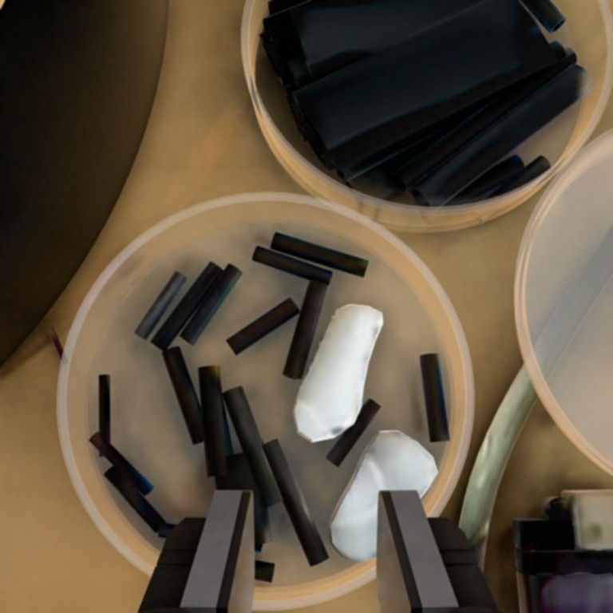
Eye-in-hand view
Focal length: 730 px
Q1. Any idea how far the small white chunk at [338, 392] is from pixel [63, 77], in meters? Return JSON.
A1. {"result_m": 0.088}

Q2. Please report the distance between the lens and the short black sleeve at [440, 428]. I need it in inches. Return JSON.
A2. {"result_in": 6.6}

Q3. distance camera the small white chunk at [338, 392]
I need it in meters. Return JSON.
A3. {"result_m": 0.167}

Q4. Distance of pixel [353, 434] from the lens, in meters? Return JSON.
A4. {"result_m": 0.169}

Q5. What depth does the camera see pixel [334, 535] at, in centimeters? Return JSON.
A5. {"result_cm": 15.9}

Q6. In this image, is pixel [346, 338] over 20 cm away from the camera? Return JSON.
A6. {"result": false}

